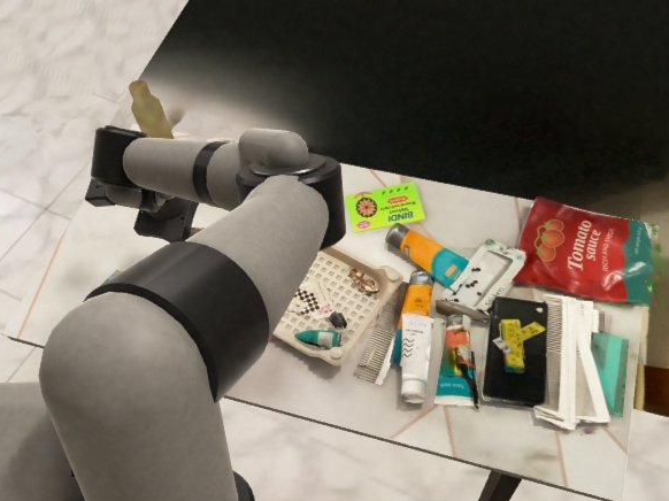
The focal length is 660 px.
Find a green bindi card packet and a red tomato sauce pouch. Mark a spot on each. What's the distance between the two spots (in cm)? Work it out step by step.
Green bindi card packet: at (395, 198), depth ~ 109.2 cm
Red tomato sauce pouch: at (581, 249), depth ~ 100.2 cm
Offset in the image plane ~ 29.3 cm
Depth offset = 109.2 - 100.2 = 9.0 cm
Distance = sqrt(offset in the image plane**2 + depth offset**2) = sqrt(29.3**2 + 9.0**2) = 30.7 cm
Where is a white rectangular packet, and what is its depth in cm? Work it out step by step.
Pixel: (501, 264)
Edge pixels: (468, 264), (506, 294)
Span in the image = sqrt((506 - 468)**2 + (294 - 264)**2) = 48 px
Physical span ~ 7.7 cm
Distance from the camera = focal length * physical span / span in the image = 660 * 7.7 / 48 = 105.9 cm
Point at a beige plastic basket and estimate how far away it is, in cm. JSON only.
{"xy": [392, 280], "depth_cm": 96.8}
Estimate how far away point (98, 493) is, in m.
0.333
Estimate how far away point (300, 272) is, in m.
0.440
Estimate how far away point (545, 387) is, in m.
0.907
